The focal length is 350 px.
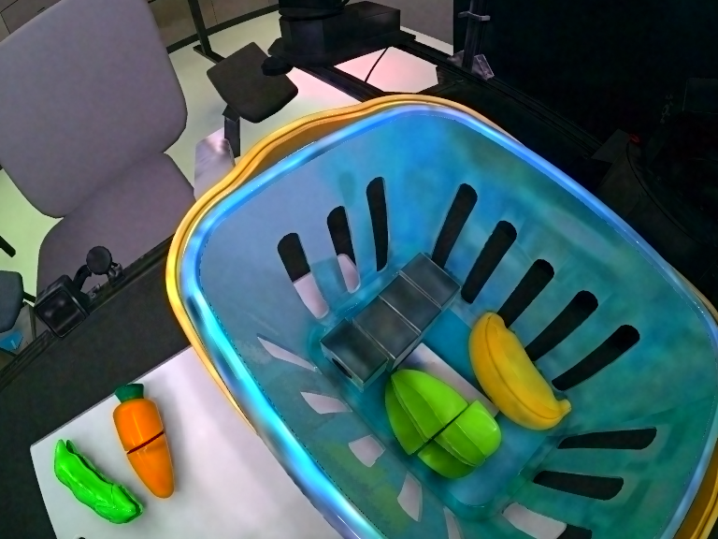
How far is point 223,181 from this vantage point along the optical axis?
156mm

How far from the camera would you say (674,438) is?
99mm

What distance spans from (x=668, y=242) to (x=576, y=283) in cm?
10.4

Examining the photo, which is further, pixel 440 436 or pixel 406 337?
pixel 406 337

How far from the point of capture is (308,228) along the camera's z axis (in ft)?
0.618

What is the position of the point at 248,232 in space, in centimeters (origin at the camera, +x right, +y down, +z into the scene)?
(-5.3, -1.8, 16.0)

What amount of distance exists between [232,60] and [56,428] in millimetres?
958

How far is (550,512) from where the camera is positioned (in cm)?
13.4

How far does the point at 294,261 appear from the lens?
0.290 m

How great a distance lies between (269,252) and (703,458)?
0.230 m

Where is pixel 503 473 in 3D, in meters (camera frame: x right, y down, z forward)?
(0.096, 0.135, 0.189)

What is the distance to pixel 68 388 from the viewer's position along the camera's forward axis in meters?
0.228

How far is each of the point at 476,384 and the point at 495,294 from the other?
0.064 metres

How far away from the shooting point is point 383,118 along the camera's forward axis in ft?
0.574

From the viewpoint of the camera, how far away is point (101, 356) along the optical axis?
246 mm

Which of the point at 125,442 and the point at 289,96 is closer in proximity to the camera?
the point at 125,442

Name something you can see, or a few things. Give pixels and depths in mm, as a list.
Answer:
- yellow banana (528, 404): 184 mm
- green toy star fruit (454, 440): 164 mm
- dark grey sushi roll (400, 295): 217 mm
- orange carrot (130, 427): 178 mm
- green pea pod (110, 500): 155 mm

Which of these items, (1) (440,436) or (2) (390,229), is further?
(2) (390,229)
